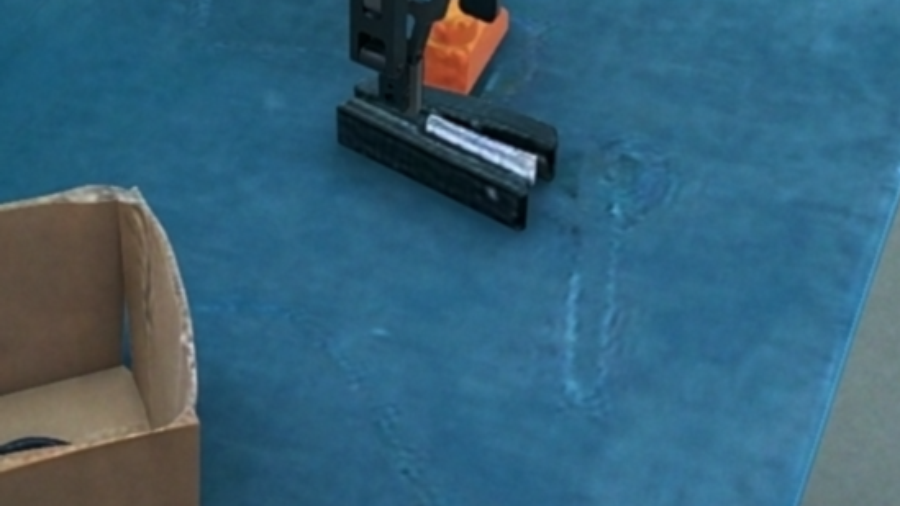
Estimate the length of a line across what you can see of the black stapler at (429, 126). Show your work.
Physical size ≈ 10.8 cm
Edge pixels: (354, 90), (534, 178)
Size in the image = √((534 - 354)² + (178 - 90)²) = 200 px
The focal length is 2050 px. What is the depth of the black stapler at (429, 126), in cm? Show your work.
Depth = focal length × physical size / size in the image = 2050 × 10.8 / 200 = 110.7 cm
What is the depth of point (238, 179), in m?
1.085
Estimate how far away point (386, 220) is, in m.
1.074
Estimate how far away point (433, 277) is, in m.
1.051
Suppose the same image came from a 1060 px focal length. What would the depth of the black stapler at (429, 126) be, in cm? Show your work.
Depth = focal length × physical size / size in the image = 1060 × 10.8 / 200 = 57.2 cm
